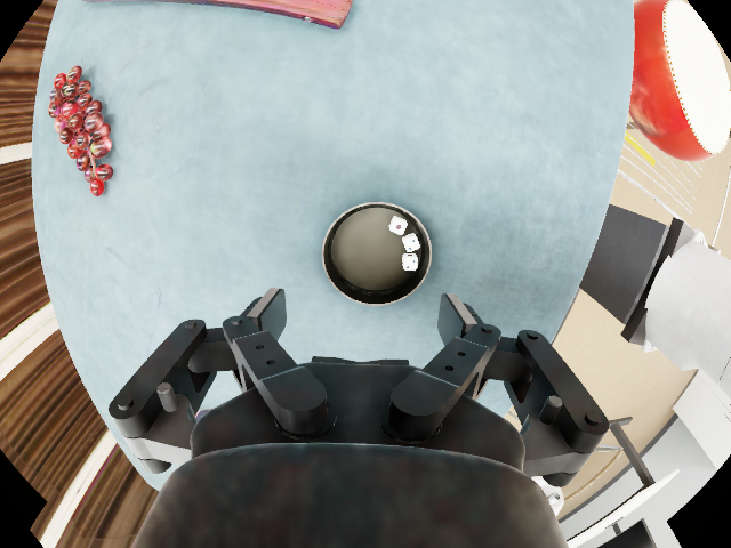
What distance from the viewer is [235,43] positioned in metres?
0.164

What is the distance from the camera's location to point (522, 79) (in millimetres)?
173

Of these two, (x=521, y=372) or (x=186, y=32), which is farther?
(x=186, y=32)

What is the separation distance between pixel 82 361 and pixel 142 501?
62.1 cm

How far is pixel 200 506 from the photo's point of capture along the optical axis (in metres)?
0.020

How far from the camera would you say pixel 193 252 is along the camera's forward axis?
0.772 ft

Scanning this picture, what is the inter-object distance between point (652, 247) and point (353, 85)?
15.20 inches

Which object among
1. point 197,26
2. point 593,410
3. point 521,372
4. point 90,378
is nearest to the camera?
point 593,410

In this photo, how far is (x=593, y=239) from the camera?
22.5 cm

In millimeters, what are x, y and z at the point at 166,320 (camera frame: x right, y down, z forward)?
(-220, 51, 266)

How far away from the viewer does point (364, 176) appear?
210mm

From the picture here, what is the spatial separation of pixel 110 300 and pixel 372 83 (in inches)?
14.57

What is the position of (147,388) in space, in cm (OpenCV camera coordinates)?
(-6.2, 3.2, 6.2)

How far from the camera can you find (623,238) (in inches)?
11.45

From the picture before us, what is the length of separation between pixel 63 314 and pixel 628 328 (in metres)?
0.812

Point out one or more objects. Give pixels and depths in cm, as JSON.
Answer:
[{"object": "dark red grapes", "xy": [80, 107], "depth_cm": 15.0}]

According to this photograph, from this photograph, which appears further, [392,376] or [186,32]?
[186,32]

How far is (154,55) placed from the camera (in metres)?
0.159
